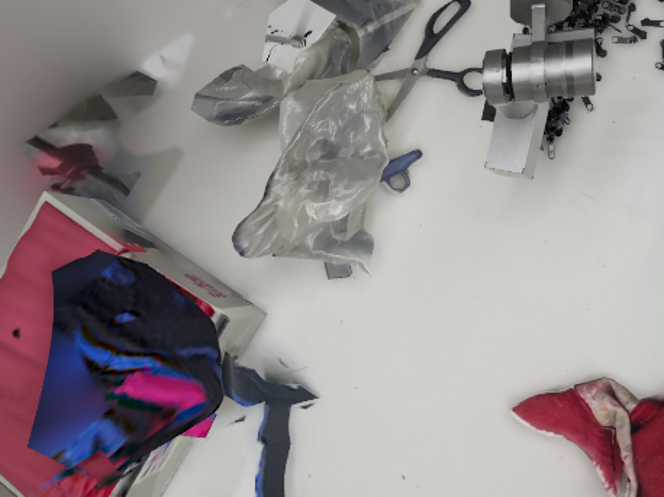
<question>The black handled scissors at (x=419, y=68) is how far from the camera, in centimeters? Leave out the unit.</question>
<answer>107.8</answer>
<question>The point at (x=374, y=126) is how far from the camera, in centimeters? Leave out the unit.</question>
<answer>96.2</answer>
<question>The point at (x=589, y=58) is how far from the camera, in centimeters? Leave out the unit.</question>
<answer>65.7</answer>
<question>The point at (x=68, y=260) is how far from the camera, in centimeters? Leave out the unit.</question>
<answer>101.4</answer>
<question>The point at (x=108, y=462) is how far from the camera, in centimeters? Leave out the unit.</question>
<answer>99.4</answer>
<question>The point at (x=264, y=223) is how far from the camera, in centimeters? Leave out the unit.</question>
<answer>95.6</answer>
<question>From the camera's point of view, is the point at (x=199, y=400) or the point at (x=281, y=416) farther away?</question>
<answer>point at (x=281, y=416)</answer>
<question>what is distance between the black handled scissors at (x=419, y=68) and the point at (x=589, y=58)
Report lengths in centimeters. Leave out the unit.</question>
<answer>44.2</answer>
